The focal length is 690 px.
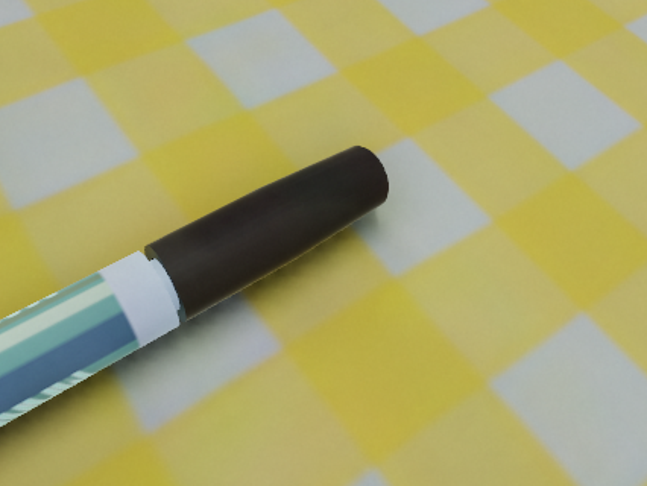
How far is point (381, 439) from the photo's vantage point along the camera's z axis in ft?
0.391

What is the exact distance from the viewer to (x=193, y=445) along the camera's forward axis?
11.7 centimetres

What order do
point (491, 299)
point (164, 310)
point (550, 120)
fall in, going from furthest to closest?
point (550, 120), point (491, 299), point (164, 310)

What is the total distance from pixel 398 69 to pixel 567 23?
55 millimetres

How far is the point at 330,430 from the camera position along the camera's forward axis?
11.9 cm

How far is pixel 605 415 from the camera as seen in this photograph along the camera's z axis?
124 mm

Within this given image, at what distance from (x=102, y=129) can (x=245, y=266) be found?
5.6 centimetres

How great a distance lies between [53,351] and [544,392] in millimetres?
85

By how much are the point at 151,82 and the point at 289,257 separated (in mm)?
65

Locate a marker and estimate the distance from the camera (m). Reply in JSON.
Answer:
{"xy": [78, 347], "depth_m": 0.110}

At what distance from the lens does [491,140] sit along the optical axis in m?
0.161

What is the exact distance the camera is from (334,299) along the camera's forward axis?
5.28 inches

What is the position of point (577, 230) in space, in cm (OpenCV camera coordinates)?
(5.6, -0.3, 14.8)

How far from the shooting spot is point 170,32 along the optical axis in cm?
17.5

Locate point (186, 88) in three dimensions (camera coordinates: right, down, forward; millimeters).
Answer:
(-33, -37, 164)

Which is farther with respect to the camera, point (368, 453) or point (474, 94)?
point (474, 94)

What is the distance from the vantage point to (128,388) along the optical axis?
122 millimetres

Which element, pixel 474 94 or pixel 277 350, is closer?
pixel 277 350
